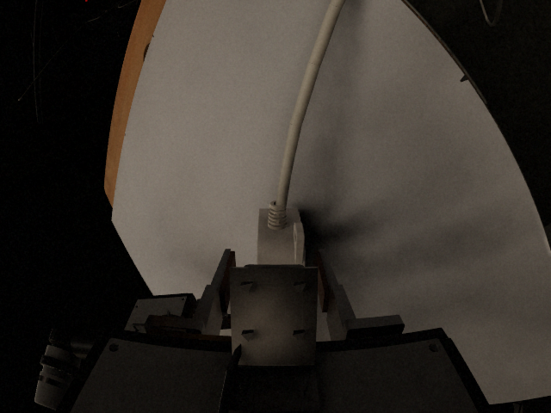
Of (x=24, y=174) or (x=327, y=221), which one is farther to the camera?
(x=24, y=174)

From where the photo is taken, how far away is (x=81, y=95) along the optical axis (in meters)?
1.37

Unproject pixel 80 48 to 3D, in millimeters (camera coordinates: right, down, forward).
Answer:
(-1023, -829, 1075)

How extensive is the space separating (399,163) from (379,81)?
50 millimetres

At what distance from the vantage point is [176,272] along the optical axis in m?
0.48

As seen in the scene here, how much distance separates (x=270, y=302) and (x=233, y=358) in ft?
0.07

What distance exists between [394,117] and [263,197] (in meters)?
0.13

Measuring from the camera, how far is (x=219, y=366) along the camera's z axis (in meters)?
0.09

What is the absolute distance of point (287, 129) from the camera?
0.658 ft

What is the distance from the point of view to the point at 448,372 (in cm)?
7.5

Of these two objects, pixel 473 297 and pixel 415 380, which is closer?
pixel 415 380

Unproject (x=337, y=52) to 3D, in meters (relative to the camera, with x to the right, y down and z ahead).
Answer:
(0.037, -0.093, 0.152)

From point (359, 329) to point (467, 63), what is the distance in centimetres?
74.5

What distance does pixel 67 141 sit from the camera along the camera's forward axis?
1.43 metres

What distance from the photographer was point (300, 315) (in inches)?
3.28

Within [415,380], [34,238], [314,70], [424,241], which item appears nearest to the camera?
[415,380]

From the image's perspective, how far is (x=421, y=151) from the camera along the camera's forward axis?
0.14 meters
